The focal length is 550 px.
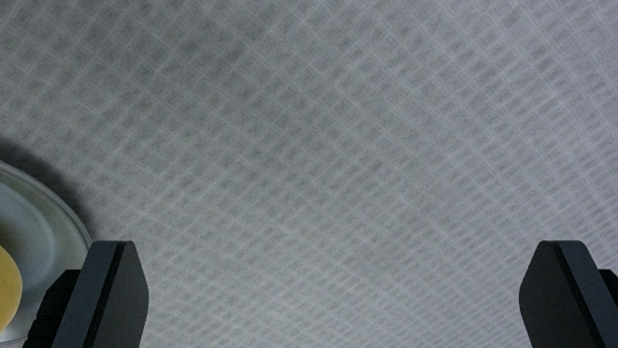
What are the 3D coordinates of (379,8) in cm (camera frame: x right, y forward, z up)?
(2.9, 22.7, 6.8)

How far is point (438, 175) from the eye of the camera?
291mm

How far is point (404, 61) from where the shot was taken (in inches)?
9.63

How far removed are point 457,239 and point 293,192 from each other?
110 mm

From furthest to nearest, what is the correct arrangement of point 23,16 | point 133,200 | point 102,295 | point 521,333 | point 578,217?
point 521,333
point 578,217
point 133,200
point 23,16
point 102,295

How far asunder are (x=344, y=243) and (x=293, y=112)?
9.5 cm

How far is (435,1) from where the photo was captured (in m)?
0.229

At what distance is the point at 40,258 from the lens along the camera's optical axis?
281 mm

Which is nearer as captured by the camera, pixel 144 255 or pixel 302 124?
pixel 302 124

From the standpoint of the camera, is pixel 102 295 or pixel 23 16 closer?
pixel 102 295

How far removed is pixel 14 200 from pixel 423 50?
0.657 feet

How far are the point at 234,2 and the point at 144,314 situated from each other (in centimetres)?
14.0

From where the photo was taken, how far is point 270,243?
304 mm

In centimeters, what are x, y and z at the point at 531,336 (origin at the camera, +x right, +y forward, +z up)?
(4.6, 11.3, -3.3)

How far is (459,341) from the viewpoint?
0.397 m

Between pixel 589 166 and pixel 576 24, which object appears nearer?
pixel 576 24

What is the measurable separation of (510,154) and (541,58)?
0.055 m

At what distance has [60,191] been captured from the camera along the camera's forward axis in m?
0.260

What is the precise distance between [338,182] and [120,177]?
4.25 inches

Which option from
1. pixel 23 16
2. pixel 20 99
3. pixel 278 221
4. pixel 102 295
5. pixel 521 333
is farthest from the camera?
pixel 521 333

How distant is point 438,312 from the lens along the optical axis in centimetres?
37.0

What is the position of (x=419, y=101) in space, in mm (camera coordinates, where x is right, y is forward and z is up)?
(52, 259, 34)

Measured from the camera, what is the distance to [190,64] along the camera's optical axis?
23.0 centimetres
